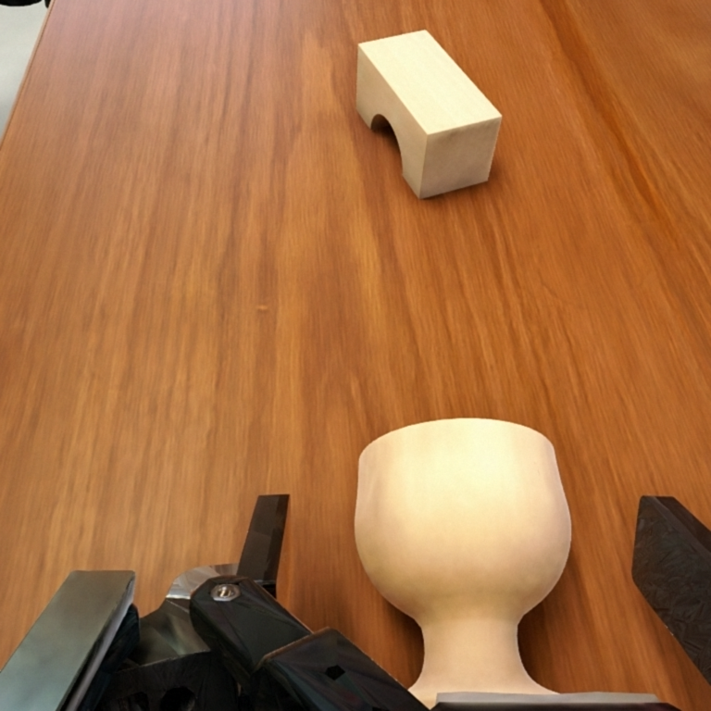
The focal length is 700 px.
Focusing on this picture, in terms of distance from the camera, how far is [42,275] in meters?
0.235

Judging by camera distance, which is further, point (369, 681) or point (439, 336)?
point (439, 336)

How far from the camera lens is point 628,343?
22.3cm

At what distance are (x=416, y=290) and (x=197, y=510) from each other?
0.101 meters

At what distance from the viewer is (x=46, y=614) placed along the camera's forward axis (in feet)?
0.322

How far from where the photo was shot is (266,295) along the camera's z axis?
232mm

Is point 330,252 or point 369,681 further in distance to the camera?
point 330,252

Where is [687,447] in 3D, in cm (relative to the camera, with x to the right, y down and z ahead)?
(9.5, 2.6, 20.1)

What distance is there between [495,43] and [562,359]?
0.181m

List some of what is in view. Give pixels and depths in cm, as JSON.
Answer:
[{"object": "light wood goblet", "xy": [475, 569], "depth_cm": 13.7}]

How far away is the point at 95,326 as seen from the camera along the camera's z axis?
22.3 centimetres

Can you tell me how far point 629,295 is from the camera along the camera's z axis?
23.5cm

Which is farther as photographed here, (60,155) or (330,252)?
(60,155)

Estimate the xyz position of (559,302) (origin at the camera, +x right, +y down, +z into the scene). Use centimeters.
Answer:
(6.8, -1.8, 23.3)

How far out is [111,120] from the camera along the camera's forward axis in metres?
0.286

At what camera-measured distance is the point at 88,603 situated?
0.101 m

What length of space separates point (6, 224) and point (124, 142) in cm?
5.8

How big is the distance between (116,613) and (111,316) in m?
0.142
